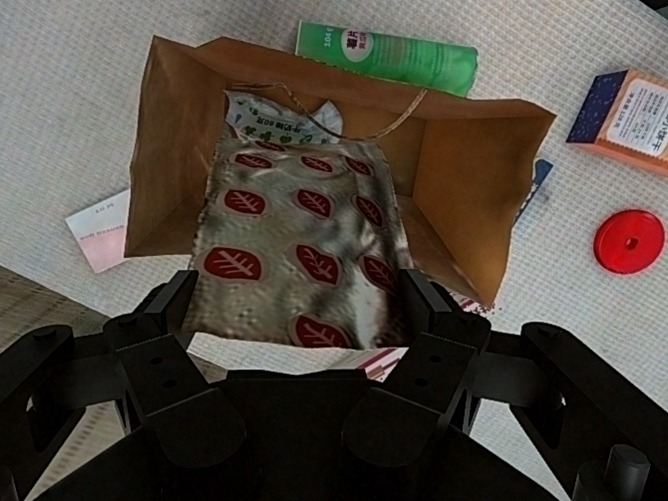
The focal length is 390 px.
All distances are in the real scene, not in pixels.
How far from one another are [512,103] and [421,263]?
0.145m

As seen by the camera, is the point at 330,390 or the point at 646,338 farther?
the point at 646,338

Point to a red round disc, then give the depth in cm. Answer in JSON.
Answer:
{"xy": [637, 254], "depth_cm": 59.7}

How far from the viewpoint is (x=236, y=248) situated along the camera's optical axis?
0.155m

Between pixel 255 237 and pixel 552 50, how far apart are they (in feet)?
1.750

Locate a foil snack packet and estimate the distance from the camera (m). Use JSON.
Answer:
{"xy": [260, 217], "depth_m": 0.169}

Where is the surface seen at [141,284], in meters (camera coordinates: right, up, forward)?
(-0.286, -0.047, 0.555)

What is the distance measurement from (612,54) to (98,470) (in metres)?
0.669

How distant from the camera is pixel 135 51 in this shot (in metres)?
0.465

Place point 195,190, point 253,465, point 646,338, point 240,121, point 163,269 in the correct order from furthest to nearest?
1. point 646,338
2. point 163,269
3. point 240,121
4. point 195,190
5. point 253,465

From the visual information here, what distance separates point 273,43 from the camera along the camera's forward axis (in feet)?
1.570

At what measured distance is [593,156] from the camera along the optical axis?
0.562m

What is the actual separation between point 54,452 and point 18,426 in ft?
0.056

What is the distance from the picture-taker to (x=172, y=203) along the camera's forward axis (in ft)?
1.142

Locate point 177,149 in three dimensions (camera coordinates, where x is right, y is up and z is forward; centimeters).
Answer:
(-14.2, 9.1, 33.6)

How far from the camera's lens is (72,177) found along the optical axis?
50.0 centimetres

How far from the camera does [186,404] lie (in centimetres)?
6.4

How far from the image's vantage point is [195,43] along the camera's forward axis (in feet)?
1.540

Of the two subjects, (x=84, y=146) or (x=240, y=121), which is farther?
(x=84, y=146)
